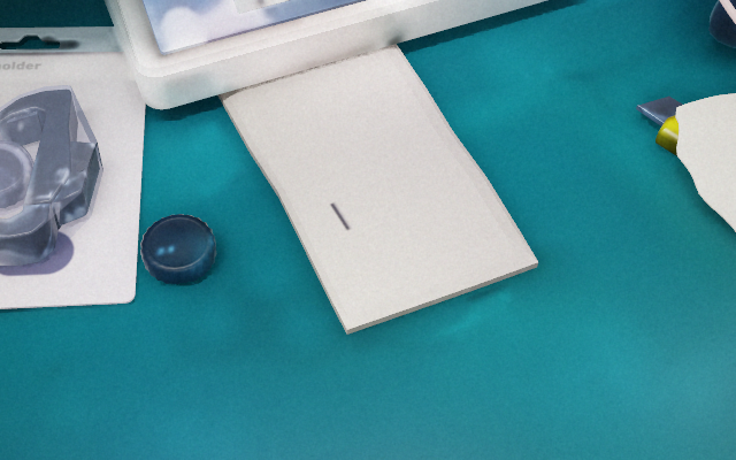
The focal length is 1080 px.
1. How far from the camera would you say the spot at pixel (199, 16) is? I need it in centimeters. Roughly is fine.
50
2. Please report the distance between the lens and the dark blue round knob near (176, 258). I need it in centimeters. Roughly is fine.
46
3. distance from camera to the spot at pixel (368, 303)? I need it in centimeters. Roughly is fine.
46
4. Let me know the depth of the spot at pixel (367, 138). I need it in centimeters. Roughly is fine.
51
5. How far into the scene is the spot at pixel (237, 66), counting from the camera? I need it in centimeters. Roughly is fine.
51
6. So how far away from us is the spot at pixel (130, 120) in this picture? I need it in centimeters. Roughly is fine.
52
